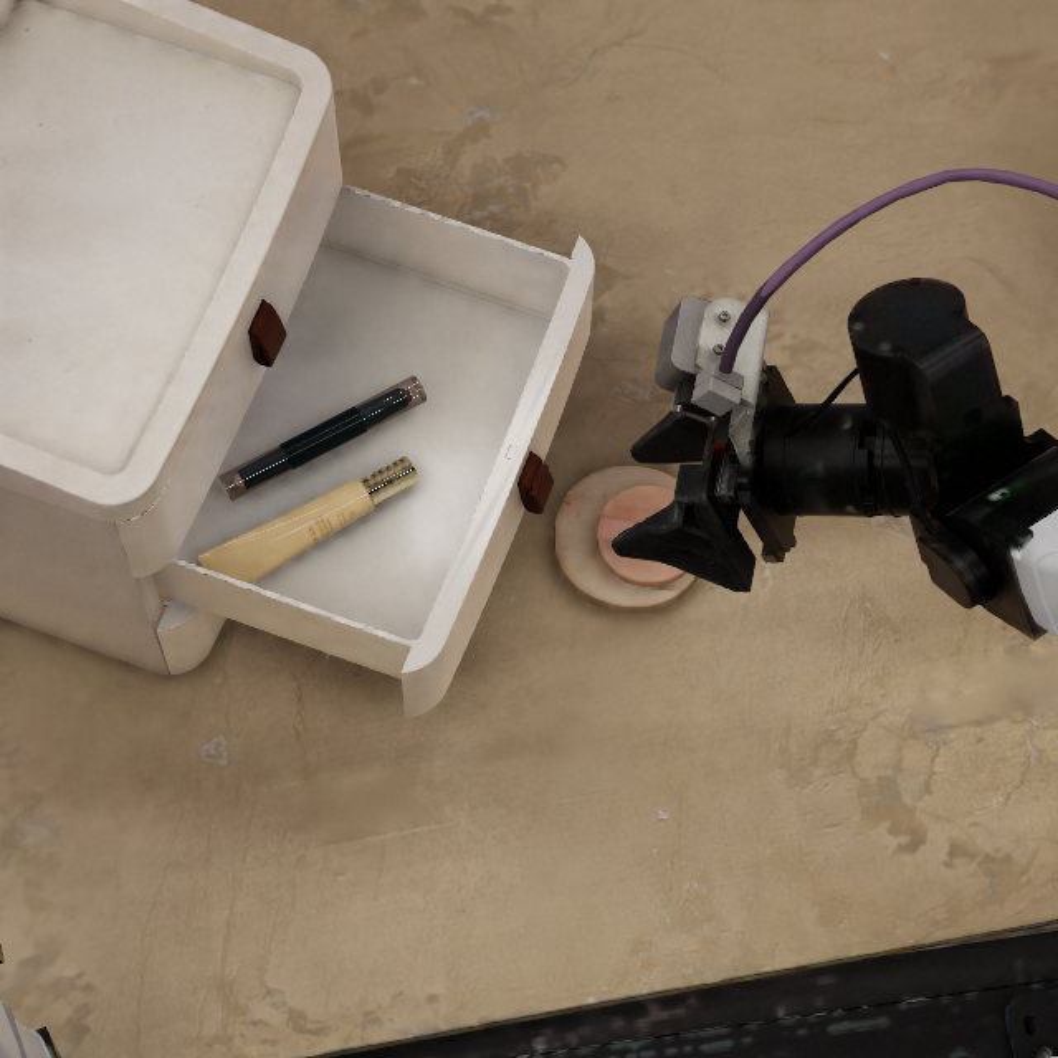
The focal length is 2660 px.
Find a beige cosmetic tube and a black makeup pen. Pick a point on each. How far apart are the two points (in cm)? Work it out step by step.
Beige cosmetic tube: pixel (316, 519), depth ~ 144.0 cm
Black makeup pen: pixel (303, 442), depth ~ 145.8 cm
Difference across the image ~ 4.4 cm
Depth difference = 145.8 - 144.0 = 1.8 cm
Total distance = sqrt(difference across the image**2 + depth difference**2) = sqrt(4.4**2 + 1.8**2) = 4.8 cm
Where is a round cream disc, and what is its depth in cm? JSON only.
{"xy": [577, 559], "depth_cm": 152.7}
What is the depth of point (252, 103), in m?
1.378
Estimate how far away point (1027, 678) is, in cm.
151.7
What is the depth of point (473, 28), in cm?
167.5
